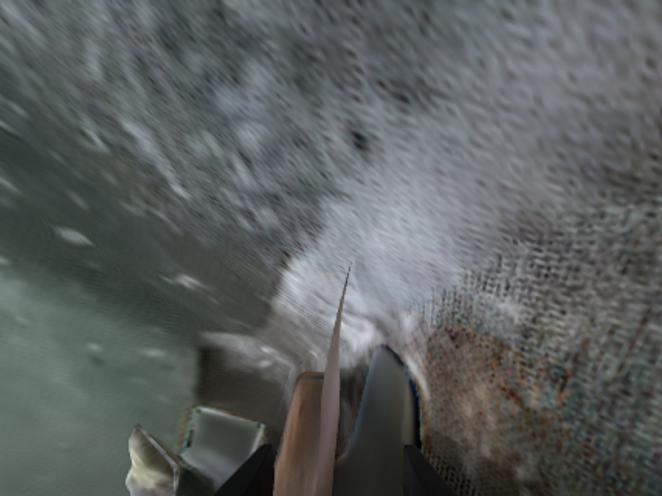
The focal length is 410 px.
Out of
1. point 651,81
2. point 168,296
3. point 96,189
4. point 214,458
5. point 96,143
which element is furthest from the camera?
point 214,458

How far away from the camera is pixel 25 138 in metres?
0.131

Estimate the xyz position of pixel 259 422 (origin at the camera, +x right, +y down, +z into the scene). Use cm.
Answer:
(-4.4, 11.0, 26.1)

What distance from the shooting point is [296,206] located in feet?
0.353

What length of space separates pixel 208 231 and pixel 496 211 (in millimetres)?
97

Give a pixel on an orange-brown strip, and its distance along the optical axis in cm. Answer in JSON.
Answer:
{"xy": [304, 428], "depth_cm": 17.4}

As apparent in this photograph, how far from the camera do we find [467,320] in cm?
11.2

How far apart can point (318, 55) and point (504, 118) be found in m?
0.033

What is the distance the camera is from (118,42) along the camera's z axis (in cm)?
9.0

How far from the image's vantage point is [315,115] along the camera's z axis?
0.264ft

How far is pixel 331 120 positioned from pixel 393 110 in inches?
0.50

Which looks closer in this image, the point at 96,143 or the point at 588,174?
the point at 588,174

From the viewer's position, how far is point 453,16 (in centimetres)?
5.9

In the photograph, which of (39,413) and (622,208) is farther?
(39,413)

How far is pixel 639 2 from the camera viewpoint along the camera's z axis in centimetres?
5.2

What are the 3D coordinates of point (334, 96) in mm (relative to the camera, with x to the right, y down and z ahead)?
(1, -28, 75)

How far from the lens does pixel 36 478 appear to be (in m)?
0.227

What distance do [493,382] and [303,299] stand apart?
79mm
